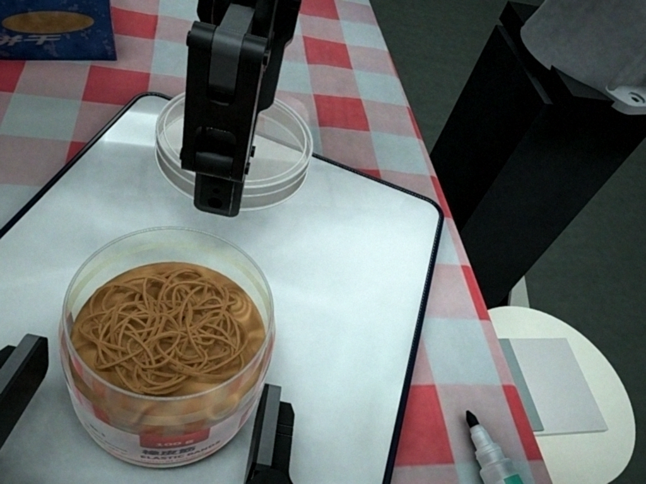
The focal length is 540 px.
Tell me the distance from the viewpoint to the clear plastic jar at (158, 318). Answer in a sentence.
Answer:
The clear plastic jar at (158, 318) appears at a camera distance of 21.5 cm.
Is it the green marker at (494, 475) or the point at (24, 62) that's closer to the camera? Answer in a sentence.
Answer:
Between the green marker at (494, 475) and the point at (24, 62), the one more in the foreground is the green marker at (494, 475).
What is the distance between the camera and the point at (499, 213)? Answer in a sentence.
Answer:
The estimated depth of the point at (499, 213) from the camera is 63.8 cm.
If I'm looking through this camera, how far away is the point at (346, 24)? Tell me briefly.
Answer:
The camera depth at the point at (346, 24) is 51.5 cm.
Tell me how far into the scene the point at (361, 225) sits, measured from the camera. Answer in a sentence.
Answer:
In camera coordinates, the point at (361, 225) has a depth of 34.4 cm.
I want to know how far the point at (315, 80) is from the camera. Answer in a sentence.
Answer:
The distance from the camera to the point at (315, 80) is 44.4 cm.
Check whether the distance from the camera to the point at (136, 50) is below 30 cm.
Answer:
No
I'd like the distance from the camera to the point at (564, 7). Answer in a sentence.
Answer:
Along the camera's viewing axis, the point at (564, 7) is 50.6 cm out.
